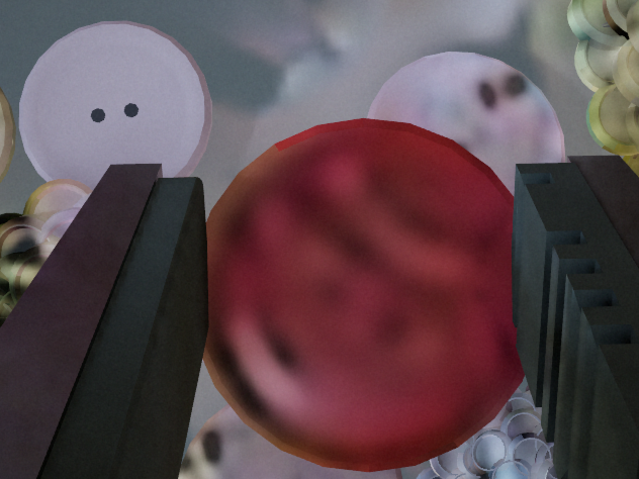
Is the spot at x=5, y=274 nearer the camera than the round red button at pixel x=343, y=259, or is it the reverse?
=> round red button at pixel x=343, y=259
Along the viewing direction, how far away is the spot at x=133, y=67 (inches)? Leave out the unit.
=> 5.4
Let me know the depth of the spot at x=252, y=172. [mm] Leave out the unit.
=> 81
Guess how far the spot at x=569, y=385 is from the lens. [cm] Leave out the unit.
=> 6.2
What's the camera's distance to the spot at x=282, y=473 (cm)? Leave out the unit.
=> 12.7
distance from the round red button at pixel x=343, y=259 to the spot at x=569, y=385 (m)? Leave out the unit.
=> 0.024
